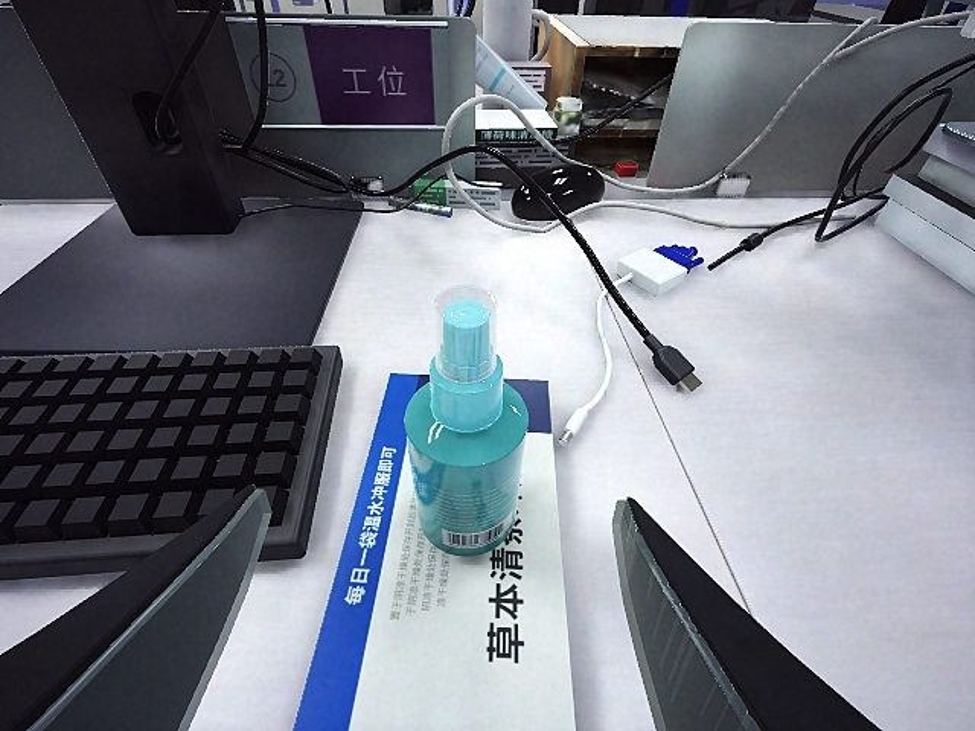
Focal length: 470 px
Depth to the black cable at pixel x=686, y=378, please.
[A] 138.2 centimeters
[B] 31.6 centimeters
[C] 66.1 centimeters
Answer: [B]
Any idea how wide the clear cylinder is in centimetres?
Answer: 1.9 centimeters
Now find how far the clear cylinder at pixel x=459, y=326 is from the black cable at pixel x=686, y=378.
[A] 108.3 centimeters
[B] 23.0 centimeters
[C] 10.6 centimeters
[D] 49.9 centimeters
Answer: [B]
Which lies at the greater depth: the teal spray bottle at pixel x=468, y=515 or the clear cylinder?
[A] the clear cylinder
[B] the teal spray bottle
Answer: [B]
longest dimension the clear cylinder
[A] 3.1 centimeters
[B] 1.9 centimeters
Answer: [A]
